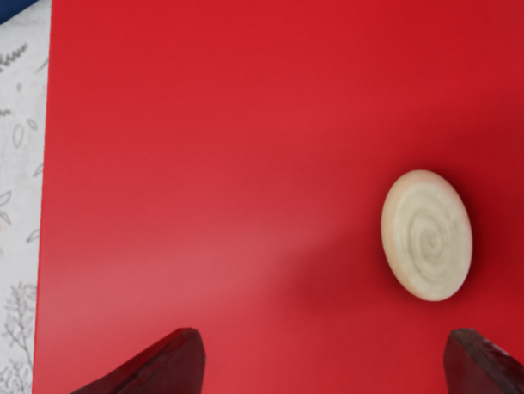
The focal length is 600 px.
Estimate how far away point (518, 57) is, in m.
0.175
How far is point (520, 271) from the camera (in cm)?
18.5
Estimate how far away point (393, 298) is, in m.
0.189
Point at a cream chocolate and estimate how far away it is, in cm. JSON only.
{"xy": [419, 214], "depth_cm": 17.0}
